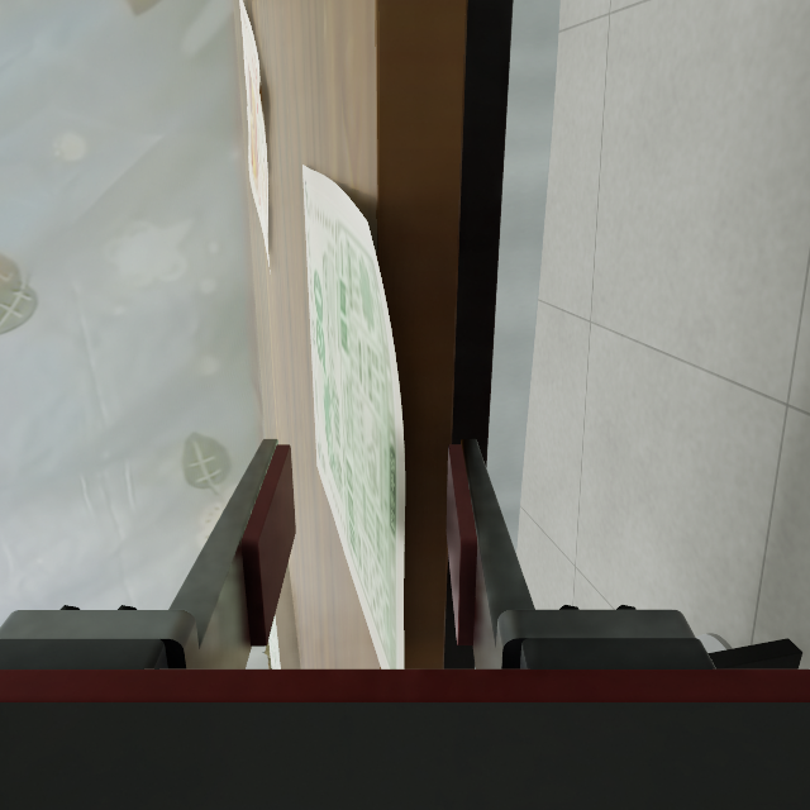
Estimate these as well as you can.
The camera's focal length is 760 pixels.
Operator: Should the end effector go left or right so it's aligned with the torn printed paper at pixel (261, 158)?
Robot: Left, no doubt.
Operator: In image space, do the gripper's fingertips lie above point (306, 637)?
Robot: Yes.
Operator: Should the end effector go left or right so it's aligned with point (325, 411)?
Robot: Left, no doubt.
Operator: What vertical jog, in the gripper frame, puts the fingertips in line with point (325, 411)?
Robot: The TCP, moving up or down in the gripper's own frame to center on point (325, 411), needs to go 0.9 inches down.
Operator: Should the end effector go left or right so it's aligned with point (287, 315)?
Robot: Left, no doubt.
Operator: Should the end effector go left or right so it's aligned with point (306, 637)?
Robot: Left, no doubt.
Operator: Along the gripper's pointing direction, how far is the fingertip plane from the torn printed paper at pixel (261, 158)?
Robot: About 13.9 inches along the axis.
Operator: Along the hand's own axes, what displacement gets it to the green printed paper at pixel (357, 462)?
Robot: Measured from the fingertips in the end effector's frame, the green printed paper at pixel (357, 462) lies 0.2 inches left, 0.5 inches down and 1.5 inches forward.
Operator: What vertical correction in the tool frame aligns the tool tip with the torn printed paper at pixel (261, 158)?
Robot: Shift 2.0 inches up to line up.
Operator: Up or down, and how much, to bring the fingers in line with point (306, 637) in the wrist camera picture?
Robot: 9.7 inches down in the tool frame.
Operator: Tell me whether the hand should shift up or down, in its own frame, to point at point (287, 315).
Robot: For pointing at point (287, 315), the required vertical shift in the gripper frame is down.
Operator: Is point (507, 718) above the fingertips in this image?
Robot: No.
